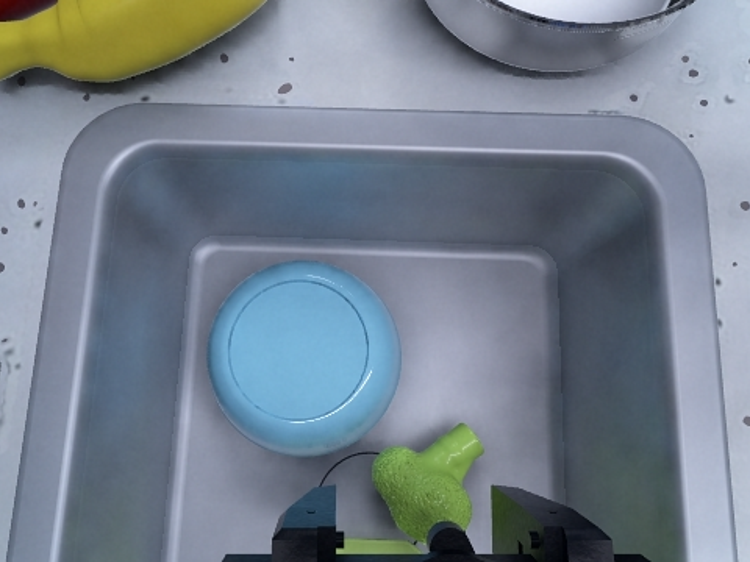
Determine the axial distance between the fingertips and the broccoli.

25 millimetres

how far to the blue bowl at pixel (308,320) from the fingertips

76 millimetres

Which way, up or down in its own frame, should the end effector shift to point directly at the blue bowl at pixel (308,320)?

up

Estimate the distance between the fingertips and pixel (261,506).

69 millimetres

